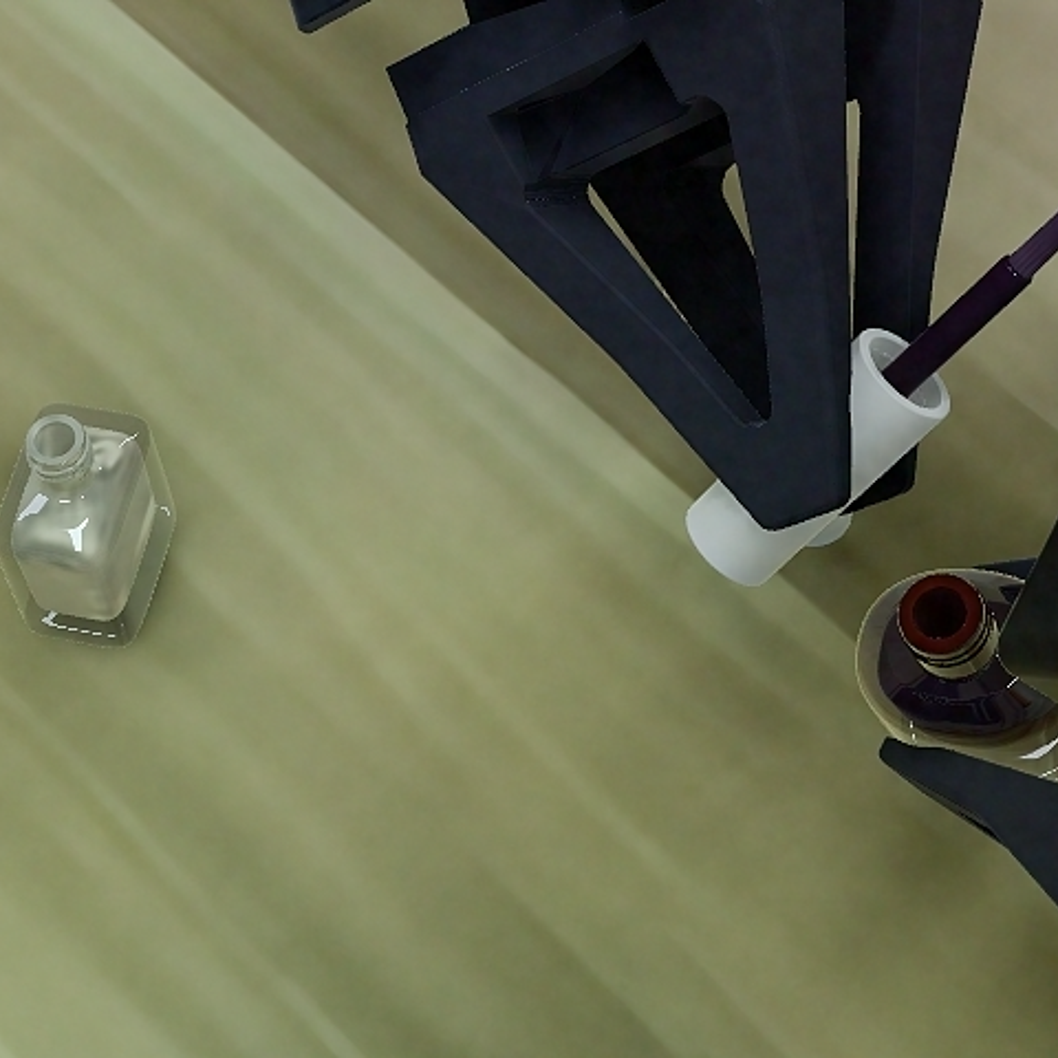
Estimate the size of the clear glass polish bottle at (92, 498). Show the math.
Physical size ≈ 4.7 cm
Endpoints: (47, 636), (122, 412)
Apparent size = √((122 - 47)² + (636 - 412)²) = 236 px
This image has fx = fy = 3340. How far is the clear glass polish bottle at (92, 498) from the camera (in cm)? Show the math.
Distance from the camera = focal length · physical size / apparent size = 3340 · 4.7 / 236 = 66.5 cm
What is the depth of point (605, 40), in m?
0.470
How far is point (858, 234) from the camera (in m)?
0.493
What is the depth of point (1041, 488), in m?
0.631
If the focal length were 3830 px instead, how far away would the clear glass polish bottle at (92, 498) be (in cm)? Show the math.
Distance from the camera = focal length · physical size / apparent size = 3830 · 4.7 / 236 = 76.3 cm
